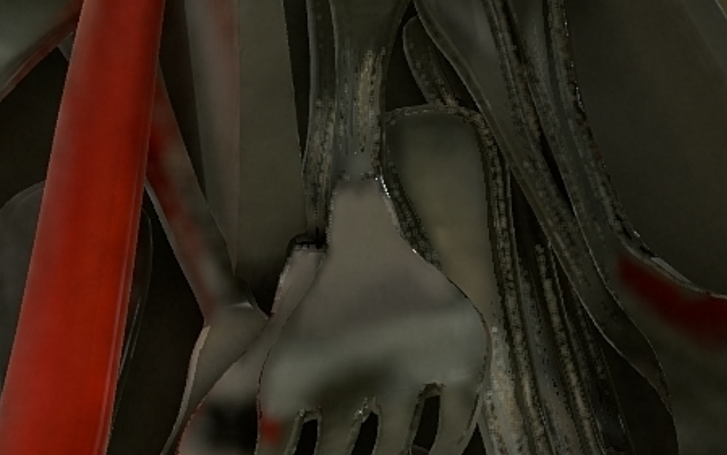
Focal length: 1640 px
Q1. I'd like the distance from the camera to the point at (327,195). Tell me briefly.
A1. It's 8.7 in away.

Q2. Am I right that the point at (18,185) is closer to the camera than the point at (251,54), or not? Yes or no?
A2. No

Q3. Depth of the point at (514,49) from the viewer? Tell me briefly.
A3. The point at (514,49) sits about 9.8 in away.

